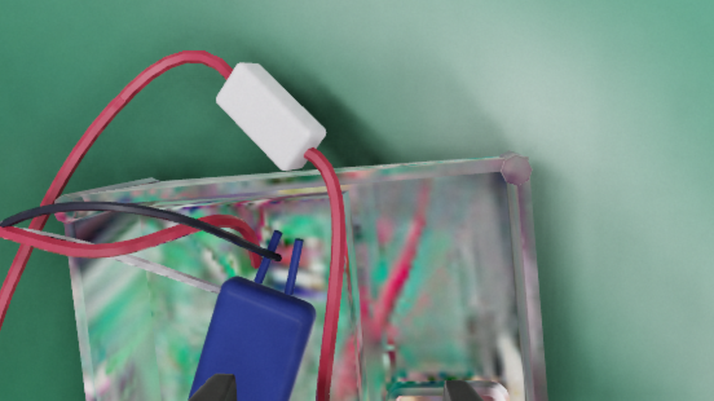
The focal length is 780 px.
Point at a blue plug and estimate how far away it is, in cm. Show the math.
Position in the image: (263, 331)
Opposite edges: (213, 310), (310, 338)
Apparent size = √((310 − 213)² + (338 − 310)²) = 101 px
Real size ≈ 1.8 cm
Depth = focal length × real size ÷ apparent size = 780 × 1.8 ÷ 101 = 13.9 cm
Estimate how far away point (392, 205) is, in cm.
14.7
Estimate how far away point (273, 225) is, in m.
0.143
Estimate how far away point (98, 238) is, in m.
0.137
